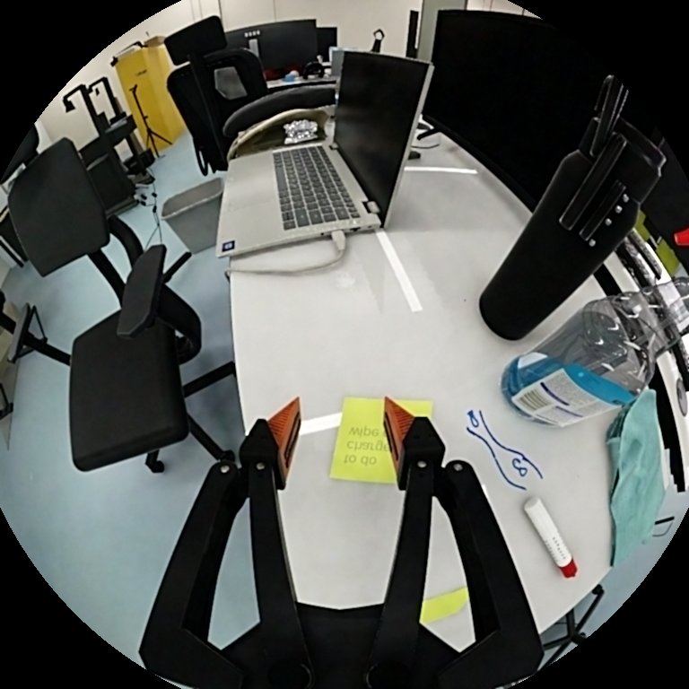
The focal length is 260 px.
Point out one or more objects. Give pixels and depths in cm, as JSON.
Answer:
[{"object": "green towel", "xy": [625, 440], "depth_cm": 17.6}, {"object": "black flask", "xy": [581, 200], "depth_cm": 9.6}, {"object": "silver laptop", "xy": [361, 159], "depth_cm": 33.7}, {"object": "office chair", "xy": [142, 362], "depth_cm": 54.9}, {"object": "spray bottle", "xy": [600, 338], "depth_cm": 11.1}, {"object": "padded mailer", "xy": [289, 123], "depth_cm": 49.0}]

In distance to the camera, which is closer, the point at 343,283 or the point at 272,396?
the point at 272,396

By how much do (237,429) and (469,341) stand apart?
962mm

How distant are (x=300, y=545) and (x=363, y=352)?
194mm

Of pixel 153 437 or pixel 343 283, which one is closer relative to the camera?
pixel 343 283

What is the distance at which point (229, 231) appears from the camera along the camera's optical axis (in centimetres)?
31.6

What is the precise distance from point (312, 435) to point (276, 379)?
63 mm

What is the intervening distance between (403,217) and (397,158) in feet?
0.365

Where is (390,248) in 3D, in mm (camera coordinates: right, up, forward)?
(60, 124, 320)

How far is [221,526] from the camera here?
8.9cm

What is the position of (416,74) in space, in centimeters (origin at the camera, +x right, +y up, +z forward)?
(7.1, 26.6, 15.4)

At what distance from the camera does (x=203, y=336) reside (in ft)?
3.722

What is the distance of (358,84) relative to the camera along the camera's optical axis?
0.266 m

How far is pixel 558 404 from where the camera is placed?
0.558ft

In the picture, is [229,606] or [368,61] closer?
[368,61]

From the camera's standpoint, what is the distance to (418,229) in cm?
33.8

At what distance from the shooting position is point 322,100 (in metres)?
0.481

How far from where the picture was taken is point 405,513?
90 millimetres
